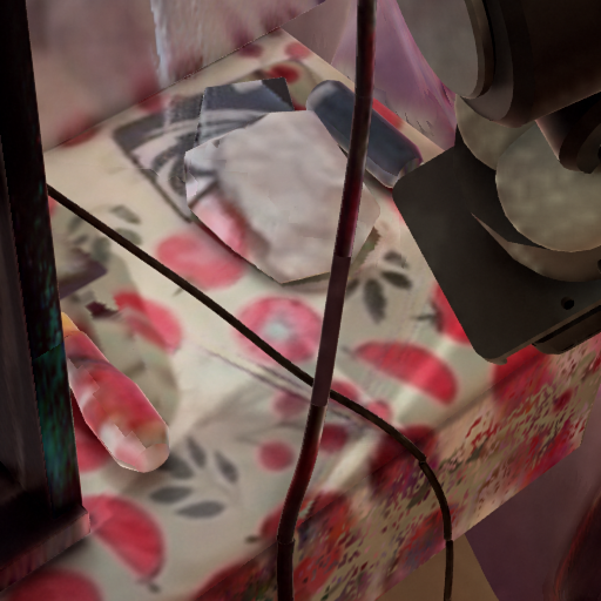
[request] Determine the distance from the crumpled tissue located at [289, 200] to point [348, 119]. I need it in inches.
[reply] 2.5 in.
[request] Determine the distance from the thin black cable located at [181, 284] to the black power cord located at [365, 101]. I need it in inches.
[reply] 4.3 in.
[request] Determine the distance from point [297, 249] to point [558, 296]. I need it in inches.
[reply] 7.6 in.
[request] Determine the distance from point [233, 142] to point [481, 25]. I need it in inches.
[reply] 14.8 in.
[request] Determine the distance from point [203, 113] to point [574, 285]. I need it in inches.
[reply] 11.4 in.
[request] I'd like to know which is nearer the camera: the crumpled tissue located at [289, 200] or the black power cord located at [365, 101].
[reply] The black power cord.
